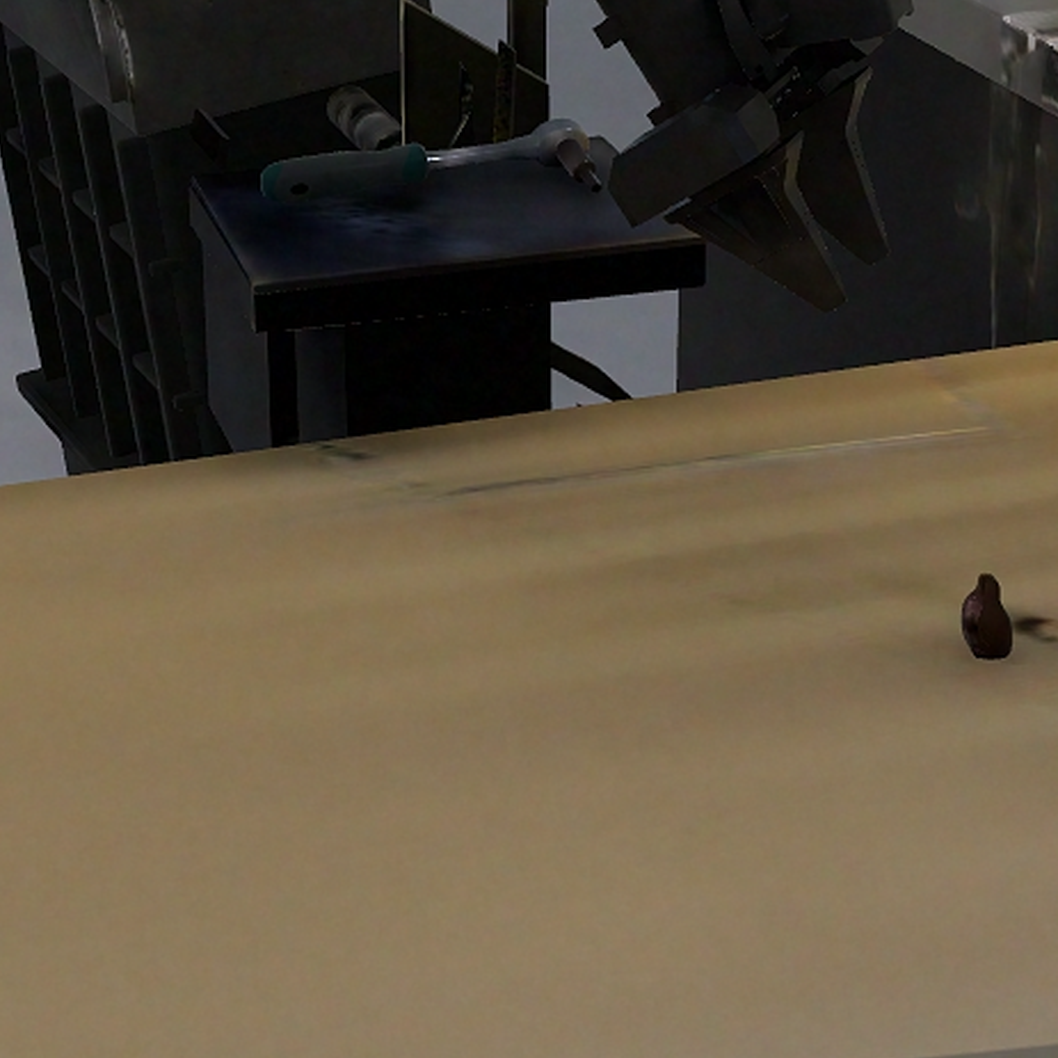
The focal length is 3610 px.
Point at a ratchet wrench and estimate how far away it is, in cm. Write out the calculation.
Position in the image: (275, 186)
Edge pixels: (269, 166), (586, 154)
Span in pixels = √((586 − 269)² + (166 − 154)²) = 317 px
Physical span ≈ 15.1 cm
Depth = focal length × physical span / span in pixels = 3610 × 15.1 / 317 = 172.0 cm
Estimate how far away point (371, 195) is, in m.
1.710
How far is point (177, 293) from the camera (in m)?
2.005
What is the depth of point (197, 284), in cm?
200.3
